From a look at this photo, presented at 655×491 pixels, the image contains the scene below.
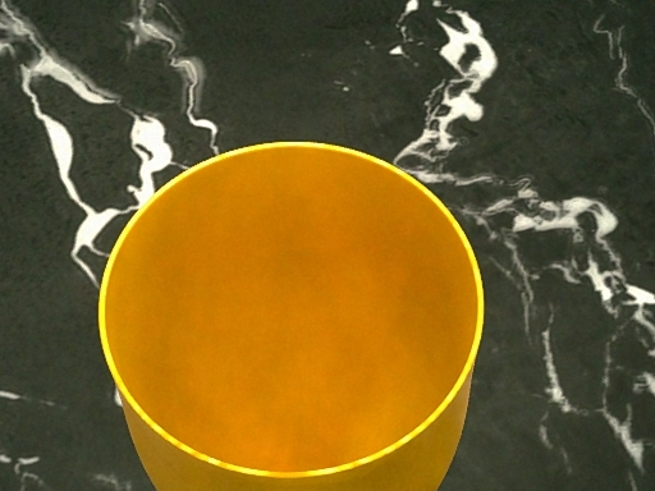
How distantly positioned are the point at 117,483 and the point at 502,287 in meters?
0.130

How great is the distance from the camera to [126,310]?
51.3 centimetres

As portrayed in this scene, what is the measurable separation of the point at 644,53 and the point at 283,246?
22.3 centimetres

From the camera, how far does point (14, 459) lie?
25.88 inches

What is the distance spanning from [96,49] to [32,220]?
0.219ft

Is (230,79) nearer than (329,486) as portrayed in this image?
No

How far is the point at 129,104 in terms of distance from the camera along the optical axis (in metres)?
0.721

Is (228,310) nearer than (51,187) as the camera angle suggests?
Yes

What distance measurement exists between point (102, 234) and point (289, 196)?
17.9 cm

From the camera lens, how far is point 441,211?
1.650 feet

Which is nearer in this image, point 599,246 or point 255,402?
point 255,402

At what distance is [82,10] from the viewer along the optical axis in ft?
2.428

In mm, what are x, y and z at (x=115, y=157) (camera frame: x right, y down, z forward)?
(-66, -27, 710)

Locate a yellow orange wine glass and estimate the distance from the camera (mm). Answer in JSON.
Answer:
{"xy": [357, 296], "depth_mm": 556}

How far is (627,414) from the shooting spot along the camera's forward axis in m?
0.661

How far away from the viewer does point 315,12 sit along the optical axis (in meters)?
0.738

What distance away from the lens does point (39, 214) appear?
700 millimetres

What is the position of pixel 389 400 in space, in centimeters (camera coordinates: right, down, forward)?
(1.5, 3.9, 56.6)
